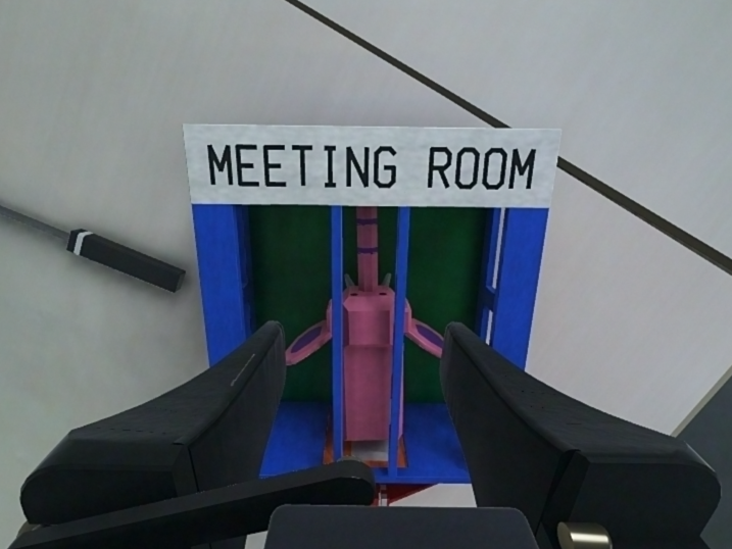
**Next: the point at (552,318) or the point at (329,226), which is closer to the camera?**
Comparing the point at (552,318) and the point at (329,226), the smaller distance from the camera belongs to the point at (329,226).

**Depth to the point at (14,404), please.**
The camera is separated from the point at (14,404) by 243 mm.

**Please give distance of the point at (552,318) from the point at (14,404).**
The Euclidean distance from the point at (552,318) to the point at (14,404) measures 358 mm.

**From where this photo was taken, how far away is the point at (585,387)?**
The point at (585,387) sits 245 mm from the camera.

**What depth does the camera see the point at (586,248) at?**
The estimated depth of the point at (586,248) from the camera is 220 mm.

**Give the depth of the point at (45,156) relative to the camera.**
The picture puts the point at (45,156) at a depth of 202 mm.

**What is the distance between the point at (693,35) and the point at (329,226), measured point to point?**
From the point at (693,35) to the point at (329,226) it is 210 mm.

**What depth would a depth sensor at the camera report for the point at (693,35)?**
The z-distance from the camera to the point at (693,35) is 191 mm.

